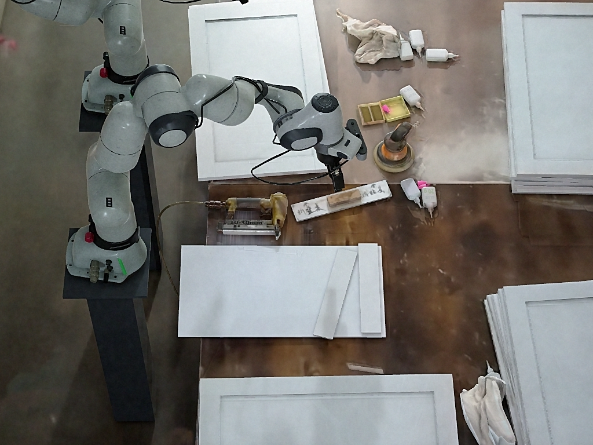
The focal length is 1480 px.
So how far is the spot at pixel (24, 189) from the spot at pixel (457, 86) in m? about 1.7 m
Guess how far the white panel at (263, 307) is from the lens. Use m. about 4.0 m
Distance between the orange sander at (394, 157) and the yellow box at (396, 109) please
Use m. about 0.2 m
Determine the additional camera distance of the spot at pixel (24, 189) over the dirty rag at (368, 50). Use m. about 0.8 m
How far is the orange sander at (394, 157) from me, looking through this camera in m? about 4.3 m
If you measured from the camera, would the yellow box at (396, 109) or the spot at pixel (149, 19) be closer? the yellow box at (396, 109)
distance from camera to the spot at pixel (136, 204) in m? about 4.8 m
